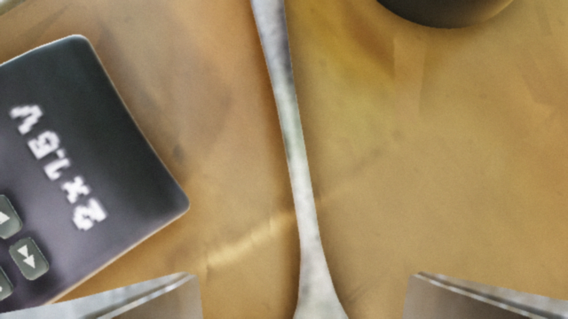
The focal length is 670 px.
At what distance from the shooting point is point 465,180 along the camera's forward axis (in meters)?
0.168

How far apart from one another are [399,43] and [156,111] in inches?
2.55

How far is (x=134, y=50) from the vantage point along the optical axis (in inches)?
6.27

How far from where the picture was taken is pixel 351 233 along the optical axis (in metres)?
0.160

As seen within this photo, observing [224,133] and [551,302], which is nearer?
[551,302]

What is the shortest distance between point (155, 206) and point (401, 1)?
0.273ft

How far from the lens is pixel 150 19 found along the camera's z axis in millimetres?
162

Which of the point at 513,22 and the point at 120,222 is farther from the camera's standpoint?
the point at 513,22

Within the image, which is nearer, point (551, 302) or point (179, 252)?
point (551, 302)

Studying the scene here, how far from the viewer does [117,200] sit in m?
0.125

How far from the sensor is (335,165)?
0.163 m

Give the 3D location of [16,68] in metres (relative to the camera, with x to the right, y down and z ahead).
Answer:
(-0.051, -0.017, 0.127)

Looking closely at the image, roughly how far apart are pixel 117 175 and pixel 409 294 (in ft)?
0.200

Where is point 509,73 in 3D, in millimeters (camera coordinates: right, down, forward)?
(60, -23, 178)

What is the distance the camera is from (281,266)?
155 millimetres

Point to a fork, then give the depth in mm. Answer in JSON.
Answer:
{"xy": [280, 71], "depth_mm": 157}

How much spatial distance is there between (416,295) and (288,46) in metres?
0.086

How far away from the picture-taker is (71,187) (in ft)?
0.403
